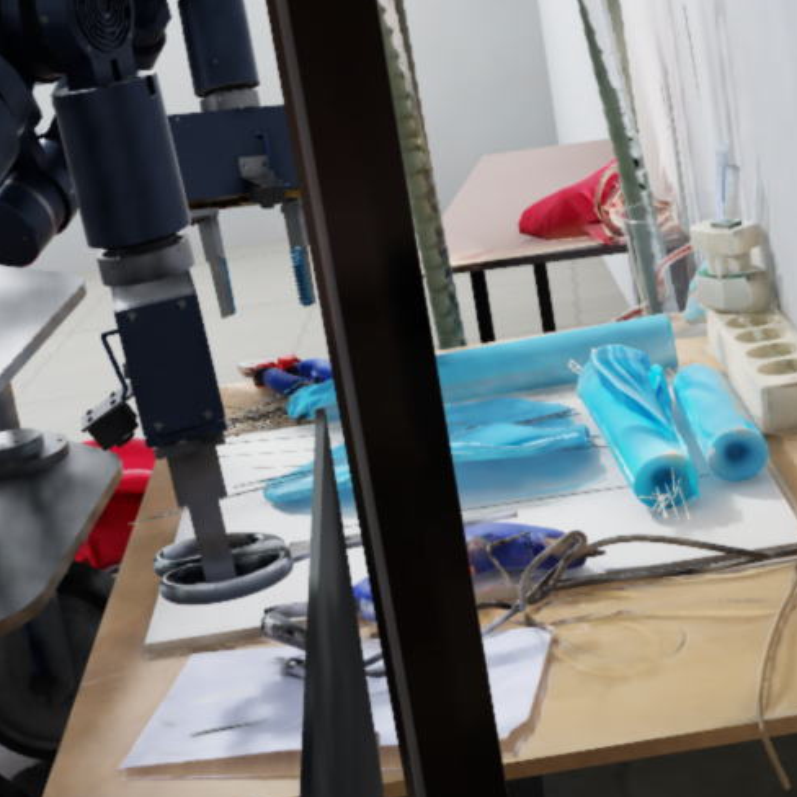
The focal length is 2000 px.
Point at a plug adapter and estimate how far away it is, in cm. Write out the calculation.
Location: (739, 283)
Edge pixels: (724, 217), (736, 311)
Size in pixels = √((736 - 724)² + (311 - 217)²) = 95 px
Physical size ≈ 7.4 cm
Distance from the camera = focal length × physical size / size in pixels = 2000 × 7.4 / 95 = 155.8 cm
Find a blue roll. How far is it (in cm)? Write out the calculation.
Location: (606, 386)
Edge pixels: (610, 451), (670, 417)
Size in pixels = √((670 - 610)² + (451 - 417)²) = 69 px
Physical size ≈ 4.7 cm
Distance from the camera = focal length × physical size / size in pixels = 2000 × 4.7 / 69 = 136.2 cm
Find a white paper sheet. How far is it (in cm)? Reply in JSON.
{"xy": [219, 703], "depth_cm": 108.2}
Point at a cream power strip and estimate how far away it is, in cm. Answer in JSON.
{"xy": [773, 348], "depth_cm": 145.7}
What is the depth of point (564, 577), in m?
1.16
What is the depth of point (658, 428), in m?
1.27
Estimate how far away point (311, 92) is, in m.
0.87
